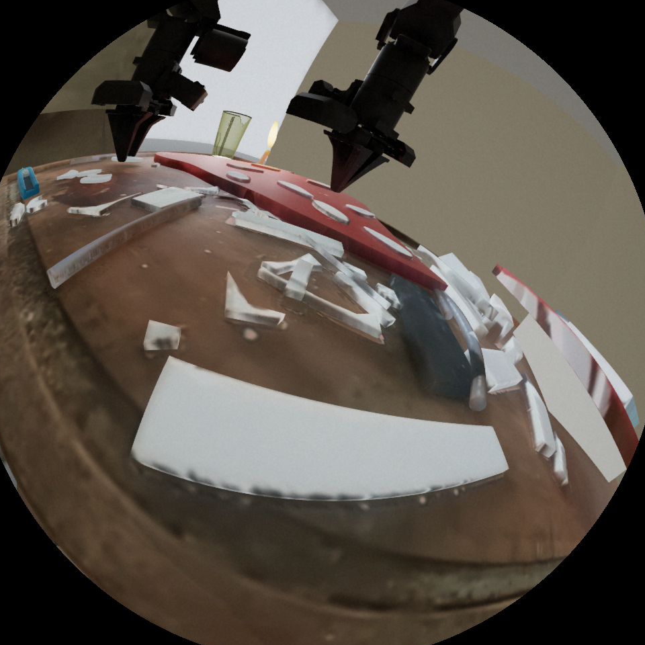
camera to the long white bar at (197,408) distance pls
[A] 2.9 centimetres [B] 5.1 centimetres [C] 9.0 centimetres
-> B
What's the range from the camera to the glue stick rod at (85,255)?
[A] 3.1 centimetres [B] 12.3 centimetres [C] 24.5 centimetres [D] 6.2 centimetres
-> D
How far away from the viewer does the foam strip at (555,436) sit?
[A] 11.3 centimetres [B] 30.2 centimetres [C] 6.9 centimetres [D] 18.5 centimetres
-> A
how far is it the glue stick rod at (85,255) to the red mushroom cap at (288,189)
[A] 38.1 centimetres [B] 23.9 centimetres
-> B
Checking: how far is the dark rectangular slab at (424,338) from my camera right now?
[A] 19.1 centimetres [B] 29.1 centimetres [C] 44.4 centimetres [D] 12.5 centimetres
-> D
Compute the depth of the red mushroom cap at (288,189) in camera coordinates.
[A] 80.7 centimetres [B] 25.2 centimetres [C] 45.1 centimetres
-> B
